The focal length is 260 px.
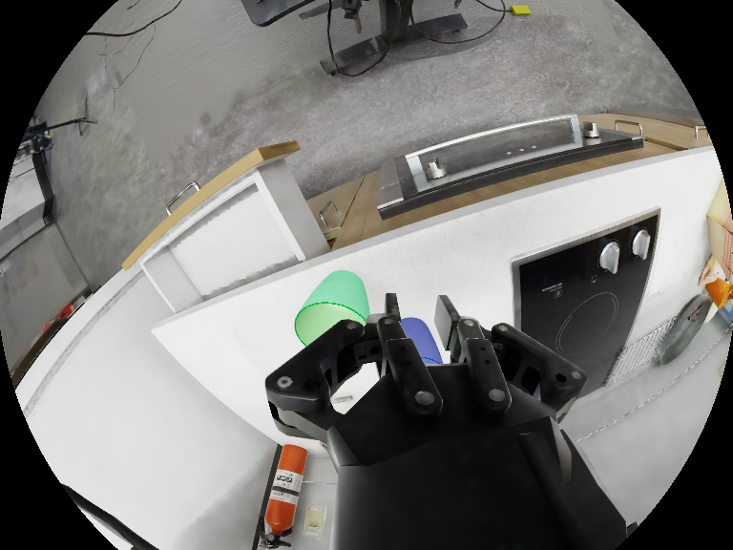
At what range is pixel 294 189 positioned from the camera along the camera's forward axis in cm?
40.0

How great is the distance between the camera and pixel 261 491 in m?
0.564

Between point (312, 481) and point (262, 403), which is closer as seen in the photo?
point (262, 403)

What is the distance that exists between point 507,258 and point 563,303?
0.133 metres

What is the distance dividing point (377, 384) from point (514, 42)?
134.5 cm

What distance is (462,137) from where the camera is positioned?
1.478 ft

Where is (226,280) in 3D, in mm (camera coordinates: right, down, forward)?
(-322, 12, 529)

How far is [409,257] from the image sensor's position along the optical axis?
28.2 centimetres

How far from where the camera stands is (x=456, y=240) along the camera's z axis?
266 millimetres

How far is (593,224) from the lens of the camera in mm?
232

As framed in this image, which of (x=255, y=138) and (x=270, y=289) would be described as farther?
(x=255, y=138)

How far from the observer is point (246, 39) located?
0.713 meters

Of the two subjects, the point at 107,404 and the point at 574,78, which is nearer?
the point at 107,404

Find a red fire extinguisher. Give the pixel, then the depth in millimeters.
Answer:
[294, 454], 623 millimeters

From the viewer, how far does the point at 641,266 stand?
24.0 cm

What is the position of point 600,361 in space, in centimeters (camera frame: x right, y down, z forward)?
(50.2, 18.5, 36.0)

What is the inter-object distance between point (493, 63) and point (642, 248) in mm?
1005

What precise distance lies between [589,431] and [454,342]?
69.5 centimetres
